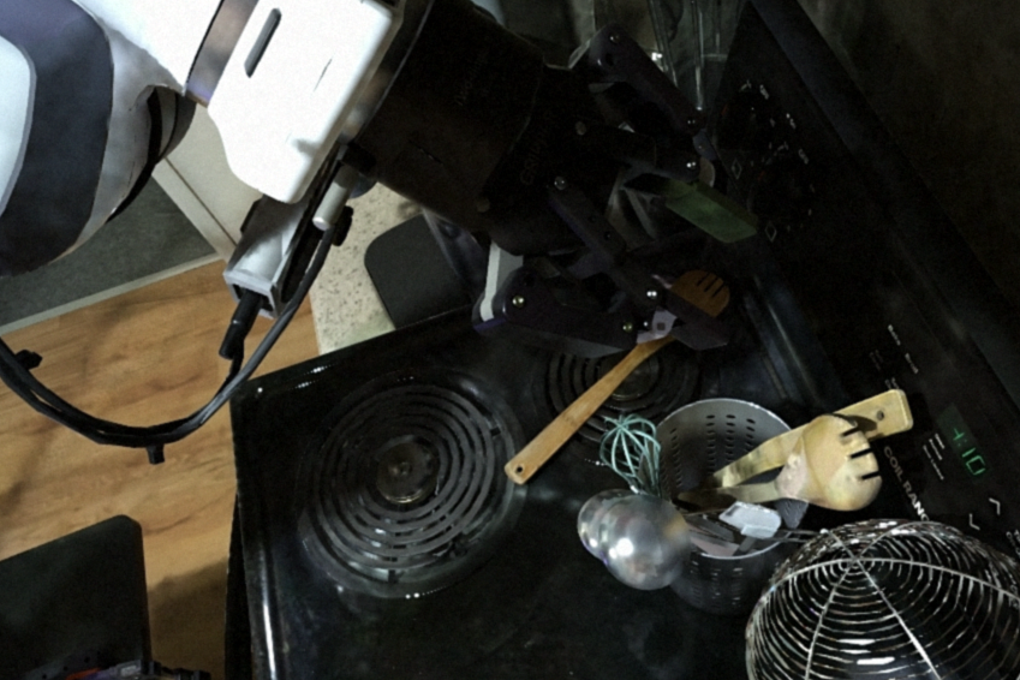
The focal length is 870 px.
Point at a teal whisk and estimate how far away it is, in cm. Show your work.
Position in the image: (656, 445)
Opposite edges: (609, 466), (659, 456)
Size in the image = sqrt((659 - 609)^2 + (466 - 456)^2) = 51 px
True size ≈ 3.6 cm
Distance = focal length * true size / size in the image = 870 * 3.6 / 51 = 61.4 cm
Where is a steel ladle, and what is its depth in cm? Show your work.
Position in the image: (657, 528)
Opposite edges: (637, 588), (681, 515)
Size in the image = sqrt((681 - 637)^2 + (588 - 515)^2) = 85 px
True size ≈ 5.7 cm
Distance = focal length * true size / size in the image = 870 * 5.7 / 85 = 58.3 cm
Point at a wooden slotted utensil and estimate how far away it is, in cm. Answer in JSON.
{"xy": [828, 453], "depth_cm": 54.4}
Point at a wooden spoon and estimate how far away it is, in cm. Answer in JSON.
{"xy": [577, 412], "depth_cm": 84.8}
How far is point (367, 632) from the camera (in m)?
0.80
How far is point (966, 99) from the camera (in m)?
0.63
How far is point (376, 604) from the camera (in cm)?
80.9
